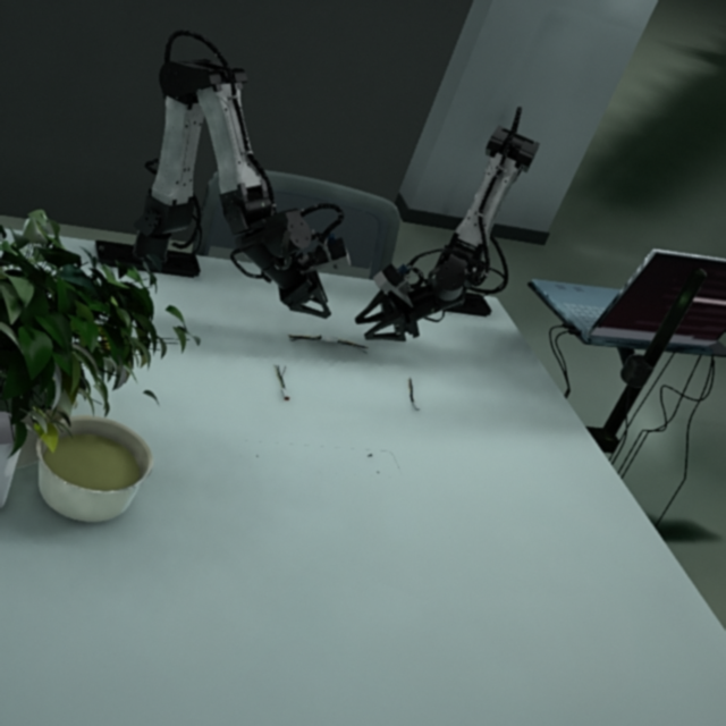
Which has the lower depth value, the spot at (x=454, y=266) or the bowl at (x=62, y=490)?
The bowl at (x=62, y=490), by the look of it.

Report the point-to-point distance between the bowl at (x=62, y=490) and the green plant at (x=26, y=349). I need it in feet.
0.8 feet or so.

What distance is the green plant at (x=26, y=349) from the camera at, in feet?
Close to 4.6 feet.

What's the as-the-crow-flies distance from the spot at (x=454, y=266) to the spot at (x=149, y=307), in feet?
About 2.3 feet.

